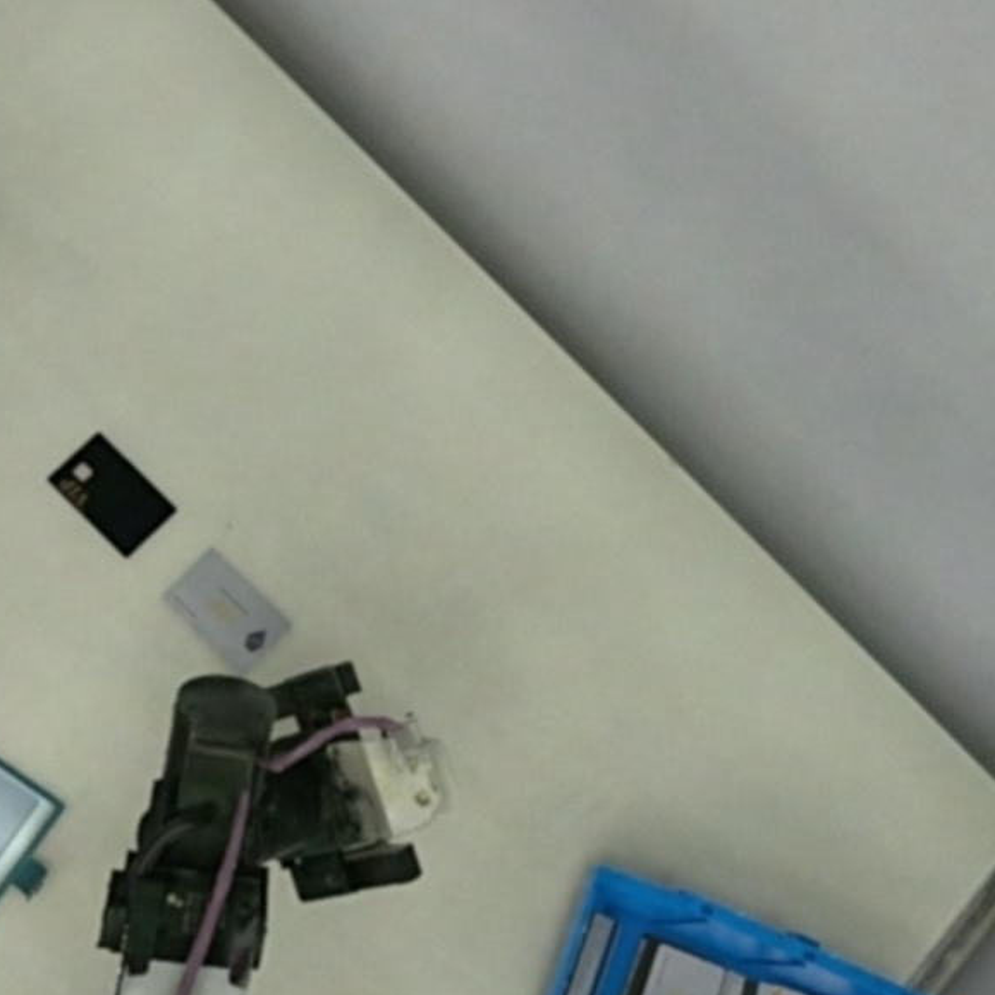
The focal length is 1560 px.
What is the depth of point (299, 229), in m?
1.243
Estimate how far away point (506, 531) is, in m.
1.220
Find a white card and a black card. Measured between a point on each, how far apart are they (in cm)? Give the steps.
White card: at (241, 641), depth ≈ 116.0 cm
Black card: at (117, 514), depth ≈ 116.4 cm
Gap across the image ≈ 13.2 cm
Depth gap = 116.4 - 116.0 = 0.4 cm
Distance = sqrt(gap across the image^2 + depth gap^2) = sqrt(13.2^2 + 0.4^2) = 13.2 cm
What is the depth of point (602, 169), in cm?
112.4
